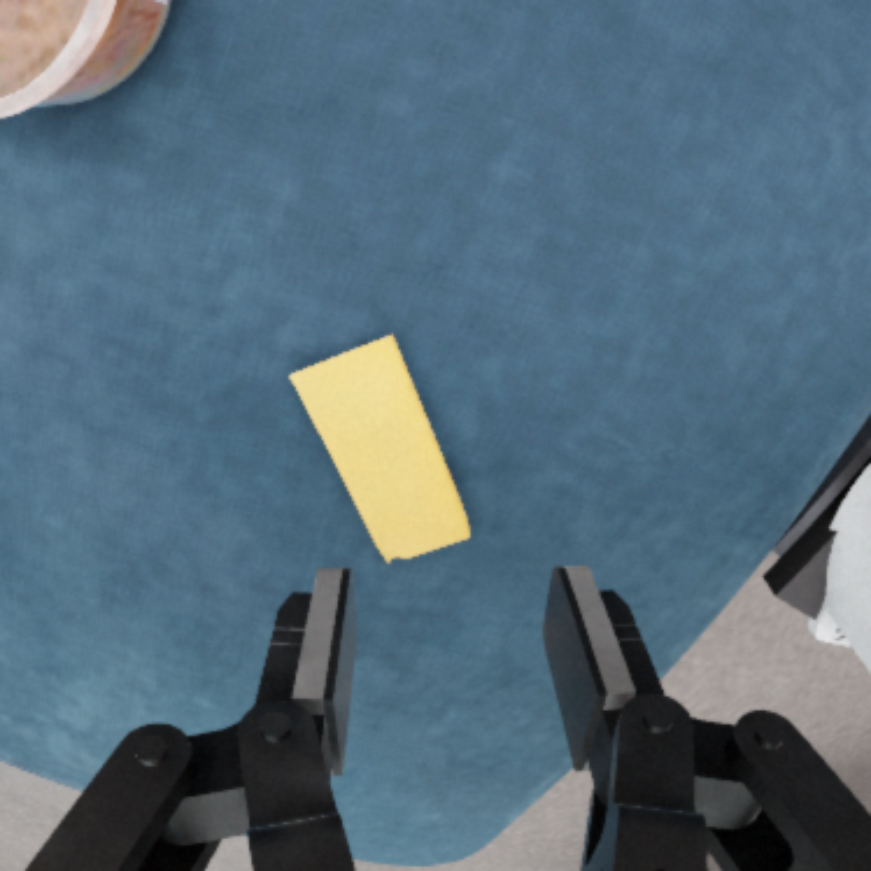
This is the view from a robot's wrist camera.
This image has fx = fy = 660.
Please report the left/right offset of point x=250, y=457 from the gripper. Tell me briefly.
Answer: Looks like 8 cm to the left.
How far is it from the fingertips to the yellow strip? Tell me briefly.
Answer: About 14 cm.
Point x=250, y=457: still ahead of the fingertips after they advance 7 cm in the direction they face? Return a boolean.
Answer: True
